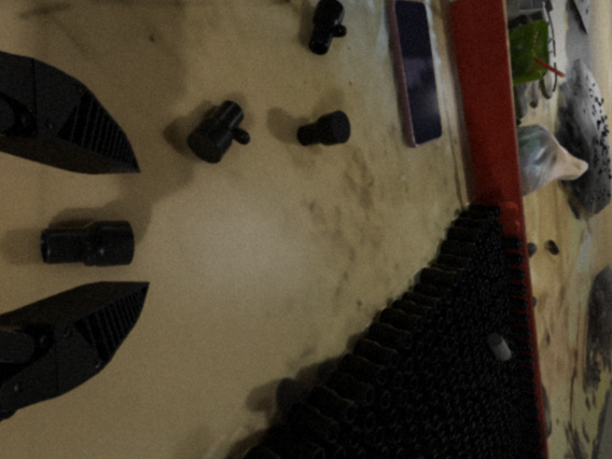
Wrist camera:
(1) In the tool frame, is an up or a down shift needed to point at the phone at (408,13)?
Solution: Up
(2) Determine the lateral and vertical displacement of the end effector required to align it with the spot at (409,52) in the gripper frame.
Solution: Right: 7.2 inches and up: 7.9 inches
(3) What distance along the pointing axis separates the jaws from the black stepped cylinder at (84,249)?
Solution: Around 0.6 inches
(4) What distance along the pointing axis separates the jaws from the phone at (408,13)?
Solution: Around 12.7 inches
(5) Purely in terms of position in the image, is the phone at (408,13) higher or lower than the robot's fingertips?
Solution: Higher
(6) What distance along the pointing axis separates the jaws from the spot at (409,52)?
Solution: Around 12.8 inches
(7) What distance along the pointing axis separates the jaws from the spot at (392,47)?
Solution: Around 12.3 inches
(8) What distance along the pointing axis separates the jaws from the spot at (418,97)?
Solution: Around 13.3 inches
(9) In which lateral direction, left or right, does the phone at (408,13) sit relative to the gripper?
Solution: Right
